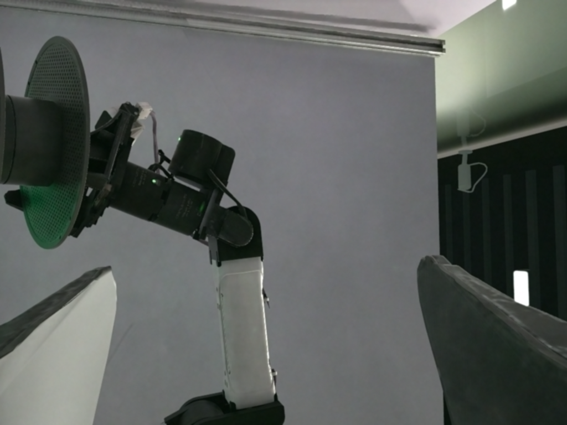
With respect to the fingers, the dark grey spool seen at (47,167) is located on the left.
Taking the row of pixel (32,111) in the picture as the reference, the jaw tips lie below it.
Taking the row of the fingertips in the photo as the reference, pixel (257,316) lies below it.
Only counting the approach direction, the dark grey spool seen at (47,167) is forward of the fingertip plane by 24.3cm.
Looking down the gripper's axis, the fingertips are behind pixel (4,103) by 22.2cm.
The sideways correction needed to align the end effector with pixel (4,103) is 19.0cm to the left.
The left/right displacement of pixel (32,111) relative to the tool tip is 20.3cm to the left.
